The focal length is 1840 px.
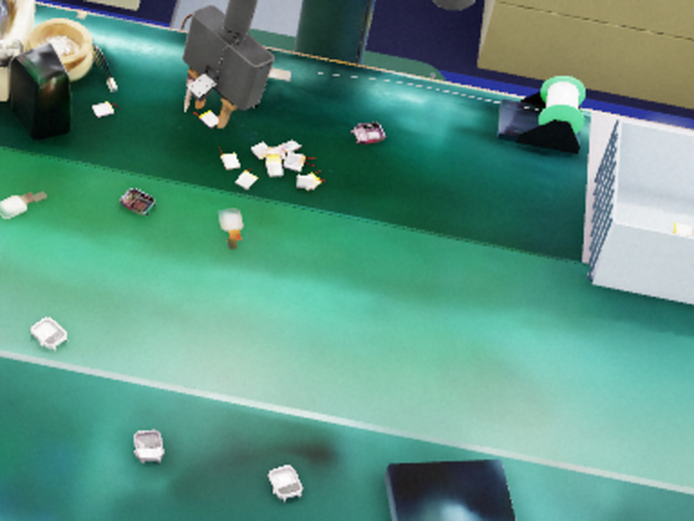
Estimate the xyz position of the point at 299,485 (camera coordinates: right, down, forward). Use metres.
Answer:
(-0.064, 0.299, 2.444)

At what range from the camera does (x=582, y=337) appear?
268.5 centimetres

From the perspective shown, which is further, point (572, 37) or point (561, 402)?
point (572, 37)

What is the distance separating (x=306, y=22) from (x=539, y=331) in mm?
909

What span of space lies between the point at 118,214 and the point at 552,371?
0.673 m

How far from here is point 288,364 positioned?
8.460 ft

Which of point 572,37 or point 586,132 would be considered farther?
point 572,37

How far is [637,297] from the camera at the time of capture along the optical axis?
274.8 centimetres

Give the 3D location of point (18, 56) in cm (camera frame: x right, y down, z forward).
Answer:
(-48.6, -30.1, 272.3)

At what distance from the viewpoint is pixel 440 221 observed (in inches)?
109.74

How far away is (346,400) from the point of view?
2.553 m

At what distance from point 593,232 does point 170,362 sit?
0.693 m

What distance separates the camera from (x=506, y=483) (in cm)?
246.7

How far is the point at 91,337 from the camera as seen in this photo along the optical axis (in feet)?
8.398

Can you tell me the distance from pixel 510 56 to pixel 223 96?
1.301 meters

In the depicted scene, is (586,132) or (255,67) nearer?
(255,67)

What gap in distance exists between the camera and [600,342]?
2.683m
